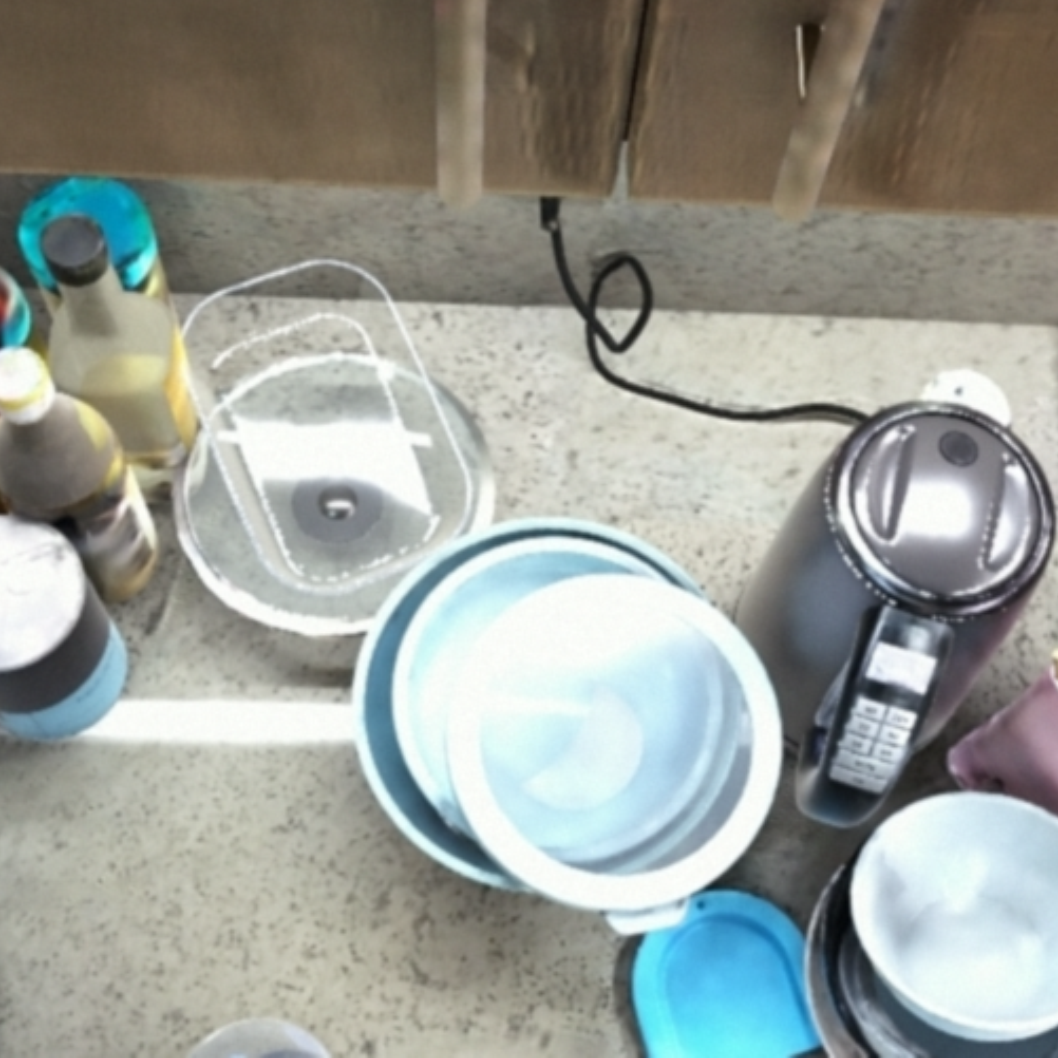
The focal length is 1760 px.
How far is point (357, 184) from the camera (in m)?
0.543
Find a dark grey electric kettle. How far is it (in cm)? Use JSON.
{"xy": [862, 638], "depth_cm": 89.7}
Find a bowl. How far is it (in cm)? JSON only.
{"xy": [1006, 945], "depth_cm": 100.1}
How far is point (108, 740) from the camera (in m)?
1.037
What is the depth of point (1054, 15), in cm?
48.0
